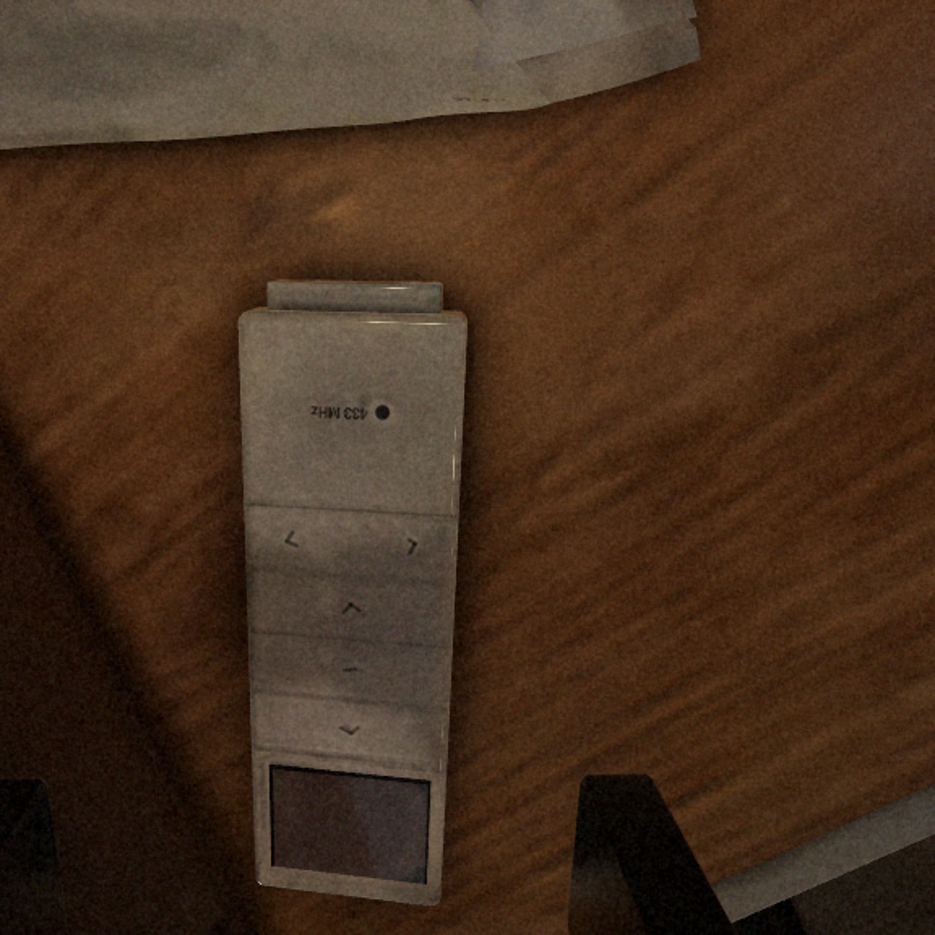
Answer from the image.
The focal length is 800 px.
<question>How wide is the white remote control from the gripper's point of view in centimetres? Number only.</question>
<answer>4.2</answer>
